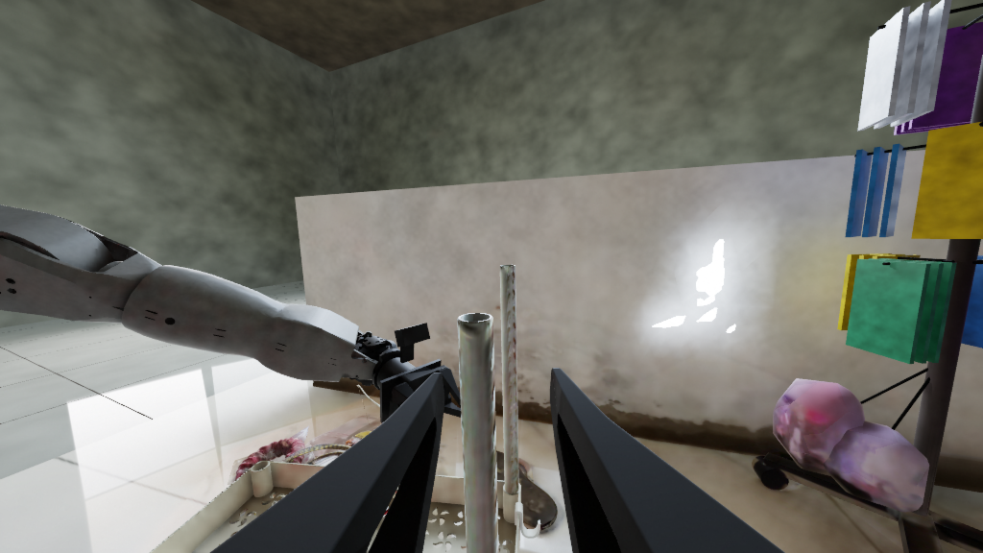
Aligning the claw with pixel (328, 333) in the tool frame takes 26.0 cm to the left and 20.5 cm down.
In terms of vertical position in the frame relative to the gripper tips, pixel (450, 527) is further down.
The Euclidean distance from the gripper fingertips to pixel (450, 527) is 31.1 cm.
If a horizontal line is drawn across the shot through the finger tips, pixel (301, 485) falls below it.
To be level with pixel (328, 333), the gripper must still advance 30.4 cm.
